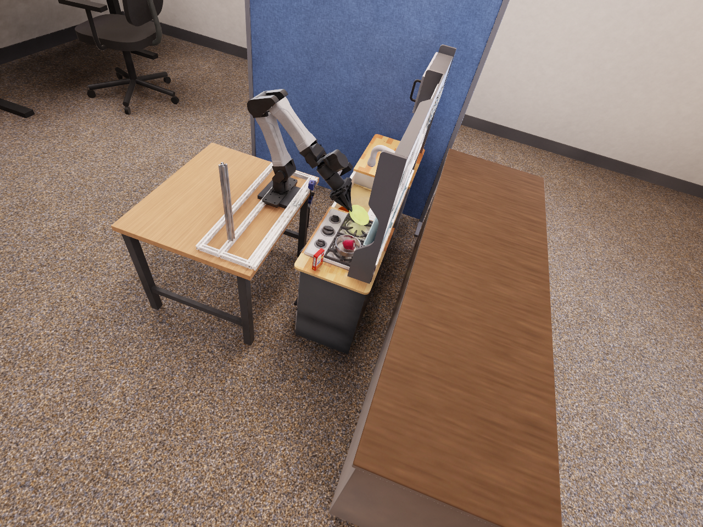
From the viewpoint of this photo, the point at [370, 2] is 1.71 m away.
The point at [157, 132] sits 2.70 m from the camera.
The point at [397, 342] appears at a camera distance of 1.05 m.
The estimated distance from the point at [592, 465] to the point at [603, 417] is 0.26 m.
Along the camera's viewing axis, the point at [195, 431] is 1.44 m out.
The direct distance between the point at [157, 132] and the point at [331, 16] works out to 1.60 m.
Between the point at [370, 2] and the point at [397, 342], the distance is 1.56 m.
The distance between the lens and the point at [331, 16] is 1.80 m.
